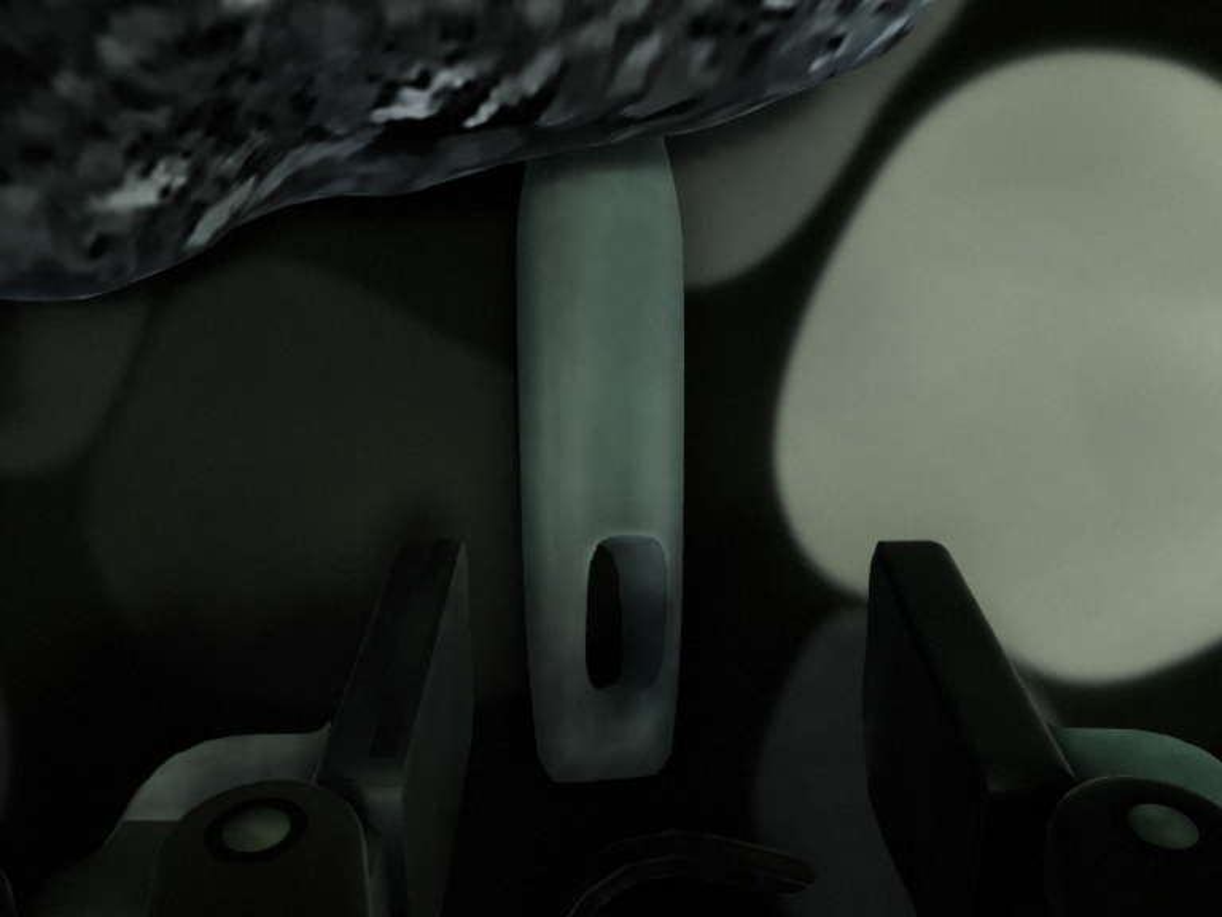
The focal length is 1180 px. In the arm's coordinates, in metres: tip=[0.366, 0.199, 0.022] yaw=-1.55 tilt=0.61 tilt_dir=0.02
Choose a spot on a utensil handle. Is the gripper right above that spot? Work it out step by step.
Utensil handle: at (629, 370)
Spot straight below the gripper: (651, 650)
Offset right in the picture ≈ -0.004 m
Offset up in the picture ≈ 0.037 m
Picture right, in the arm's axes = (cos(yaw), sin(yaw)) = (cos(-1.55), sin(-1.55)) = (0.021, -1.000)
Picture up, in the arm's axes = (-sin(yaw), cos(yaw)) = (1.000, 0.021)
Move = offset right × picture right + offset up × picture up = -0.004 × (0.021, -1.000) + 0.037 × (1.000, 0.021) = (0.037, 0.005) m
Target = tip + move = (0.366, 0.199) + (0.037, 0.005) = (0.403, 0.204) m
Length of the move = √(0.037² + 0.005²) = 0.037 m
Lined up (within 0.02 m)? 0.037 ≥ 0.02, so no
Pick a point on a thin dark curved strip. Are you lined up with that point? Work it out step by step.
Thin dark curved strip: at (565, 900)
Spot straight below the gripper: (651, 650)
Offset right in the picture ≈ -0.012 m
Offset up in the picture ≈ -0.032 m
Picture right, in the arm's axes = (cos(yaw), sin(yaw)) = (cos(-1.55), sin(-1.55)) = (0.021, -1.000)
Picture up, in the arm's axes = (-sin(yaw), cos(yaw)) = (1.000, 0.021)
Move = offset right × picture right + offset up × picture up = -0.012 × (0.021, -1.000) + (-0.032) × (1.000, 0.021) = (-0.032, 0.011) m
Target = tip + move = (0.366, 0.199) + (-0.032, 0.011) = (0.334, 0.210) m
Length of the move = √((-0.032)² + 0.011²) = 0.034 m
Lined up (within 0.02 m)? 0.034 ≥ 0.02, so no
